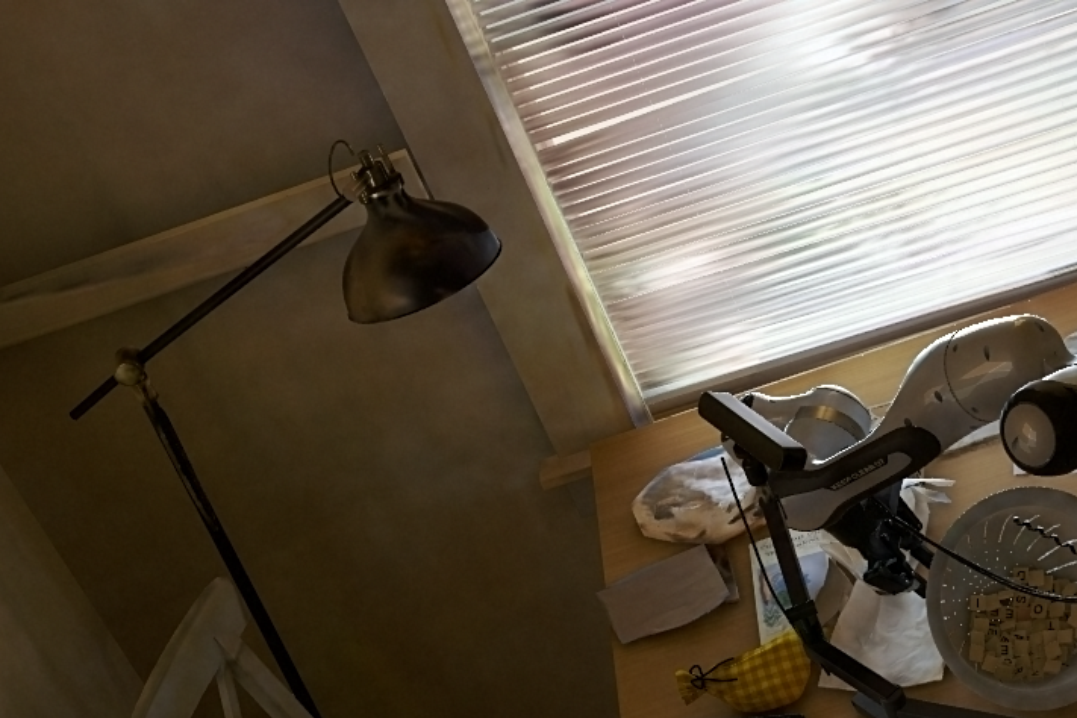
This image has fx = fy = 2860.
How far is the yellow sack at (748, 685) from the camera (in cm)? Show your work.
Actual span ≈ 7.6 cm
Edges: (737, 655), (757, 711)
Span in the image = √((757 − 737)² + (711 − 655)²) = 59 px
Distance from the camera = focal length × actual span / span in the image = 2860 × 7.6 / 59 = 368.4 cm
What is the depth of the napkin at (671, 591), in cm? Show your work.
Actual span ≈ 16.0 cm
Edges: (610, 623), (717, 569)
Span in the image = √((717 − 610)² + (623 − 569)²) = 120 px
Distance from the camera = focal length × actual span / span in the image = 2860 × 16.0 / 120 = 381.3 cm
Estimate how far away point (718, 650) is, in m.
3.698
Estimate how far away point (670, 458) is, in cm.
402.0
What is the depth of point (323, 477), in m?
4.138
